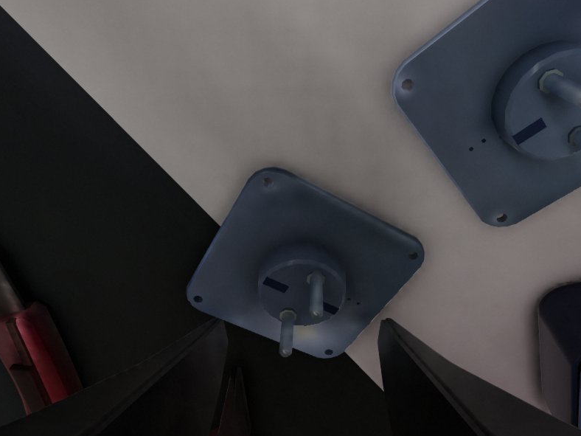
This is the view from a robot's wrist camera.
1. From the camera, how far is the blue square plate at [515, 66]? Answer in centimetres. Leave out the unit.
10.1
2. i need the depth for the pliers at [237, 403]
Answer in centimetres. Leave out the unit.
17.6
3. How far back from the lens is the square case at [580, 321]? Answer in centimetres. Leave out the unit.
12.9
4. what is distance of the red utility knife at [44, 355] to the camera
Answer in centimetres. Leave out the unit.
16.1
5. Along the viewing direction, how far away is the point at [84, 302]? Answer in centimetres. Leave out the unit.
16.0
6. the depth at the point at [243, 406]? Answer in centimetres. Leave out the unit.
17.7
